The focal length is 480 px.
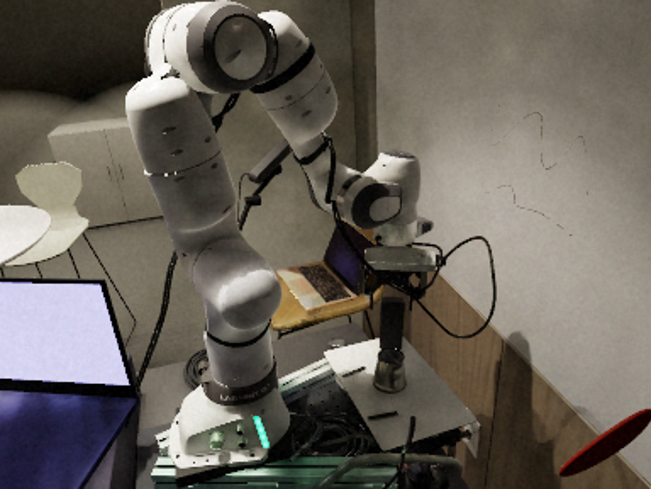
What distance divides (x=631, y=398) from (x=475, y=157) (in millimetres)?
654

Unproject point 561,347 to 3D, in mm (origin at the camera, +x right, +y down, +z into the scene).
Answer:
(518, 224, 1053)

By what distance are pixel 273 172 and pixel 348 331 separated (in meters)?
0.482

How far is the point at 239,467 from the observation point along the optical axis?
2.730 ft

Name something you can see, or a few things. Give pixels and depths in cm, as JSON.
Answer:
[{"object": "flat white board", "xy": [438, 410], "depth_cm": 93.2}, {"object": "laptop", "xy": [31, 342], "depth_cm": 85.8}, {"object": "white chair", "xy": [43, 248], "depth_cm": 229.5}, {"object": "shiny metallic container", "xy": [387, 370], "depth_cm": 96.0}, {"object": "grey cable coil", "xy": [307, 425], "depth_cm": 95.7}]

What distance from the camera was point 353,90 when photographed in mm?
2131

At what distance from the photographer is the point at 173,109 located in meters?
0.590

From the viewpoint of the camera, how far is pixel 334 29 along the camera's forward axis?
6.568ft

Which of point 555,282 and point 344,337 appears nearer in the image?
point 555,282

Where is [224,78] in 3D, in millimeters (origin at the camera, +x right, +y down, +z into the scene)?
(-119, -195, 563)

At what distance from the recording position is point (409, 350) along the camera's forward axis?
1101 millimetres

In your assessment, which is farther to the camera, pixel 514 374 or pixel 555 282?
pixel 514 374

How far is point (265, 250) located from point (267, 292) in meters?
1.701

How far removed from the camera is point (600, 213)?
879mm

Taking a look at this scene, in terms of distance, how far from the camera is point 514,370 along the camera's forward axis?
1.259 metres

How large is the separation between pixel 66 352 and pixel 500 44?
109.3 cm

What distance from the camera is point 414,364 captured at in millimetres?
1057

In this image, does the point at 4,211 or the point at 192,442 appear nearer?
the point at 192,442
